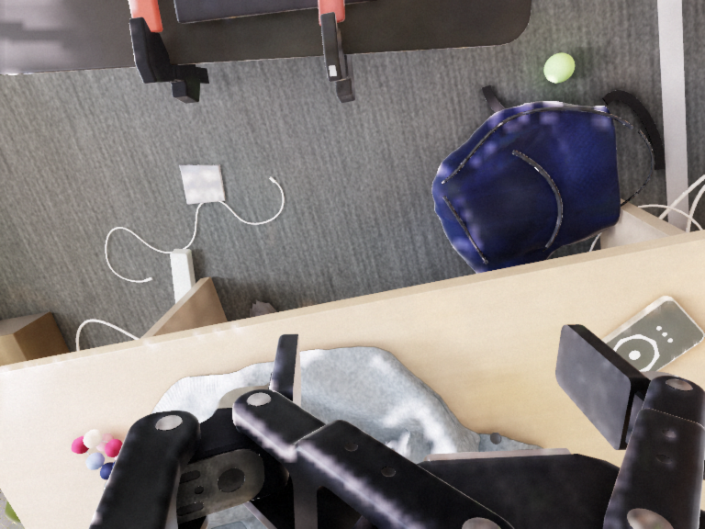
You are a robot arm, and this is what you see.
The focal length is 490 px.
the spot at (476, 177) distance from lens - 111.1 cm
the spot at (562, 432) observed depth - 64.5 cm
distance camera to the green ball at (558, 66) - 108.8 cm
